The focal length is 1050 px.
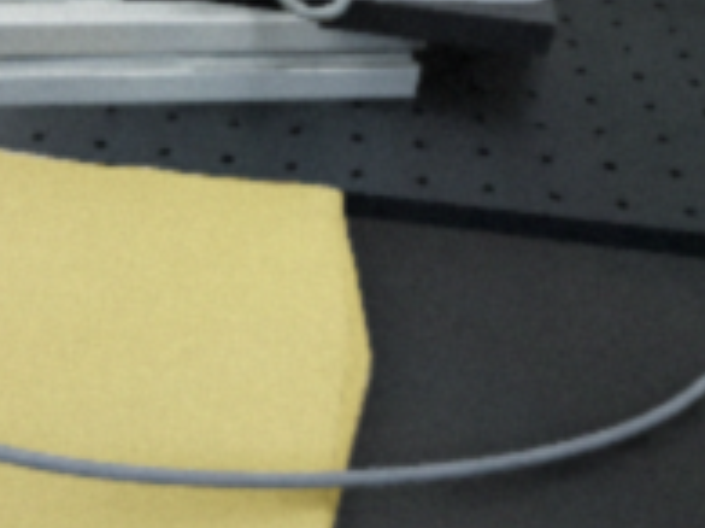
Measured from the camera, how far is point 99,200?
369 millimetres

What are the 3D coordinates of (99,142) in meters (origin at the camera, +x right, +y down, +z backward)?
(-0.101, -0.048, -0.409)

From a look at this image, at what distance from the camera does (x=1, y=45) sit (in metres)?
0.397

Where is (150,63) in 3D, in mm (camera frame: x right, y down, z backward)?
(-85, -84, -432)

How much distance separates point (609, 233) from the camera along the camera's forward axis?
1.377ft

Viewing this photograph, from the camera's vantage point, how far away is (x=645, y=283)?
16.15 inches

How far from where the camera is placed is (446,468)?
0.302m

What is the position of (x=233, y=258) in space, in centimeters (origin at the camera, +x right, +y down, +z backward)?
(-4.1, -0.2, -35.7)

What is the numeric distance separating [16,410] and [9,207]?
9.5 centimetres

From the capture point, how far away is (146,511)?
273 millimetres

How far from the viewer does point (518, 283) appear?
399 millimetres

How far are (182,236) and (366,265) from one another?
7.2 cm

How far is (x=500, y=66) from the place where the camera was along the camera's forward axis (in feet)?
1.633

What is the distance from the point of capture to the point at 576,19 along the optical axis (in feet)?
1.785
